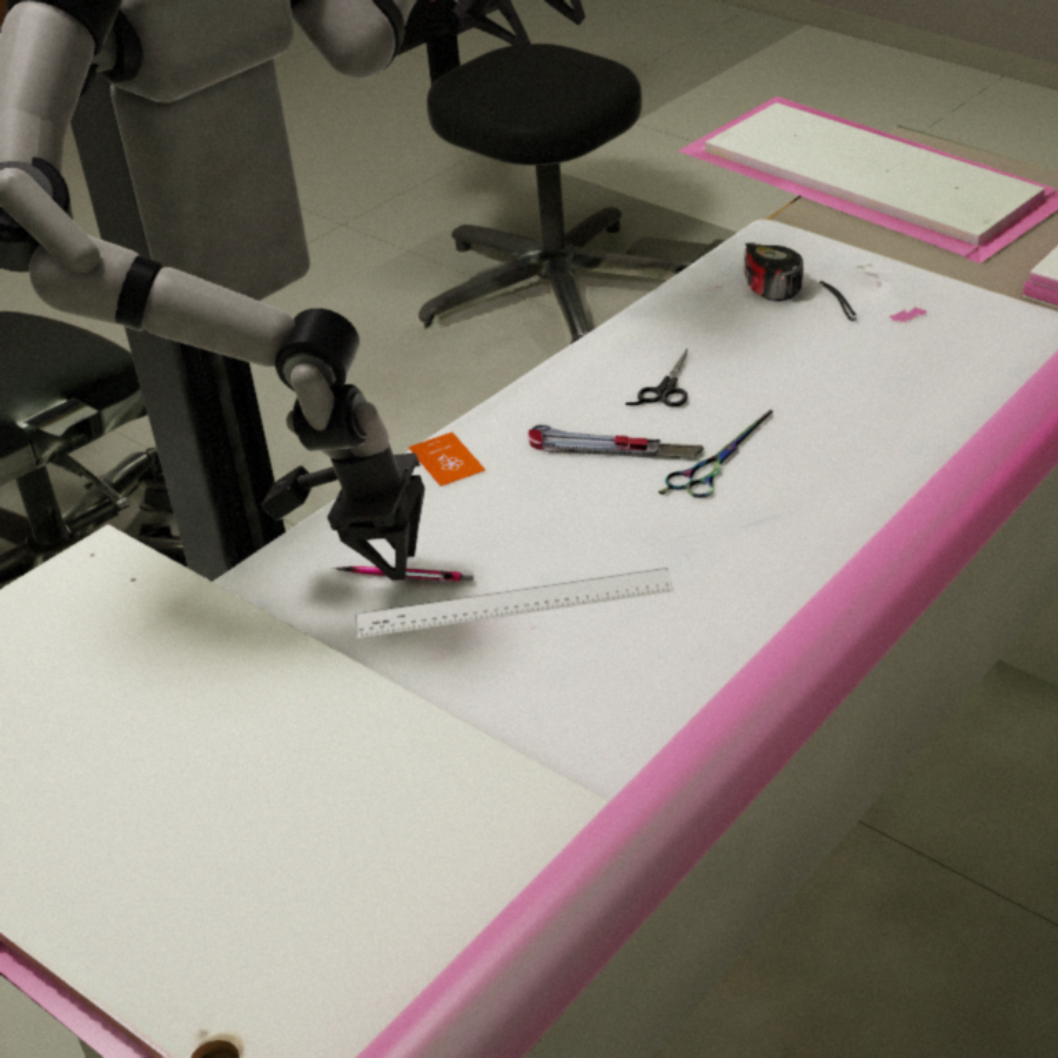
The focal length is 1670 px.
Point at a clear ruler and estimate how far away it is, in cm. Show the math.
Position in the image: (371, 619)
Edge pixels: (356, 626), (670, 579)
Apparent size = √((670 − 356)² + (626 − 579)²) = 317 px
Real size ≈ 30.9 cm
Distance = focal length × real size / apparent size = 1670 × 30.9 / 317 = 162.8 cm
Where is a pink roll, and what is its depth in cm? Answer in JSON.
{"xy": [951, 511], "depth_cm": 161.5}
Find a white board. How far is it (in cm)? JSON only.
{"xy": [1003, 205], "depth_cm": 224.7}
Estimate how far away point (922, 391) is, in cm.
192.8
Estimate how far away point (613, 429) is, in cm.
187.5
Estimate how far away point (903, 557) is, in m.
1.559
